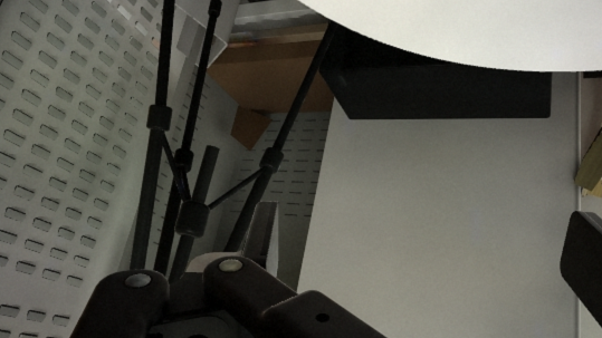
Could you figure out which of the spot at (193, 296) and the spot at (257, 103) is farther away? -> The spot at (257, 103), by depth.
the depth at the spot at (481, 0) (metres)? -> That's 0.457 m.
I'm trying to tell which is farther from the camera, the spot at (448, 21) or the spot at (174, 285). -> The spot at (448, 21) is more distant.
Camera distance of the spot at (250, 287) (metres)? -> 0.105 m from the camera.
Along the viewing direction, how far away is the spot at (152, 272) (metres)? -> Roughly 0.111 m from the viewpoint.
